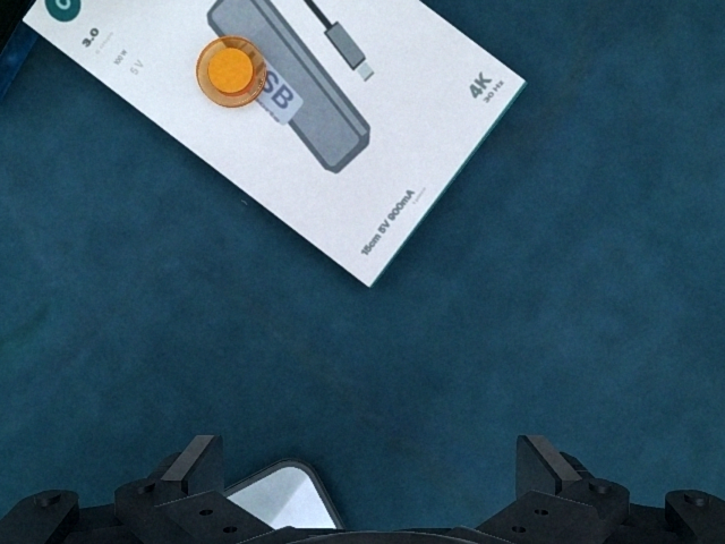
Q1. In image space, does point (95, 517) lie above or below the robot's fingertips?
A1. below

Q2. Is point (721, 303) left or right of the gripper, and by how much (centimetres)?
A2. 16.3 cm to the right

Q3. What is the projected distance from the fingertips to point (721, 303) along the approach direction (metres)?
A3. 0.104 m

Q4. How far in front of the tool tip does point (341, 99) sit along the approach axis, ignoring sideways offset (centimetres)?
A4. 8.9 cm

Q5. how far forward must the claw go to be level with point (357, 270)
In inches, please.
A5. 3.3 in

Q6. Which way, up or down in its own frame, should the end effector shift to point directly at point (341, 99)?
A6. up

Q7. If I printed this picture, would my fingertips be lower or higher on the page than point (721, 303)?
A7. lower

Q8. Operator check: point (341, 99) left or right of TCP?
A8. left

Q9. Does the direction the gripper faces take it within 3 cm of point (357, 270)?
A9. no

